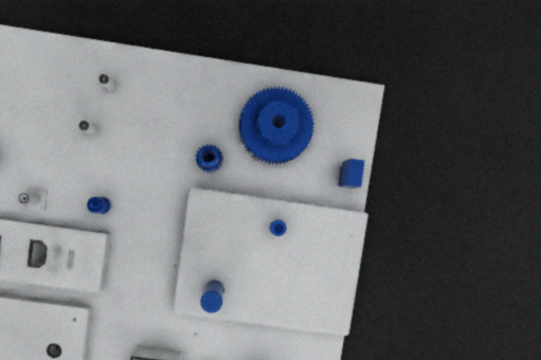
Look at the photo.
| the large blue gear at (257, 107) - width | 0.062 metres |
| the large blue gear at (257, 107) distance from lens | 0.257 metres |
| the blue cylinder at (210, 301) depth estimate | 0.224 metres |
